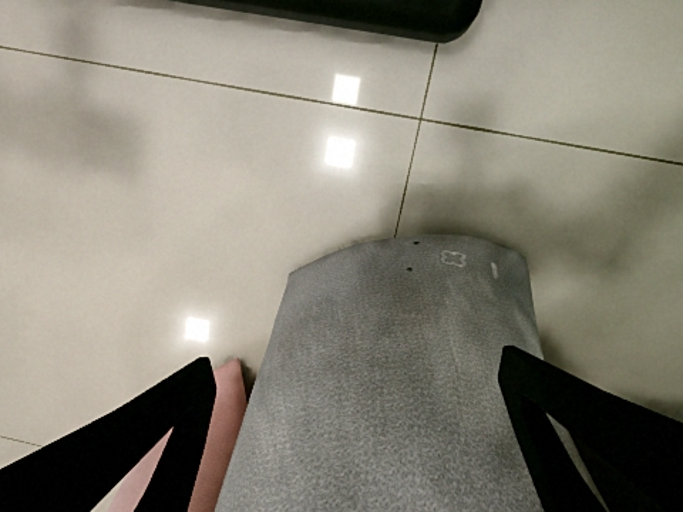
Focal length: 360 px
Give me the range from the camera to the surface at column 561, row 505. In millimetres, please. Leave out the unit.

84

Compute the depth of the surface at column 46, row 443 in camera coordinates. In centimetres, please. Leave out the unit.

60.9

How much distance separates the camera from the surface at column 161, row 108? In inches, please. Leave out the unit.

16.7

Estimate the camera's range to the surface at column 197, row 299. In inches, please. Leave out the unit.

19.4

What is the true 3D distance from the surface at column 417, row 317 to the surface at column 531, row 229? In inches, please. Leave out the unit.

9.0

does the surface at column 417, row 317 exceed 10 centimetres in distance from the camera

Yes

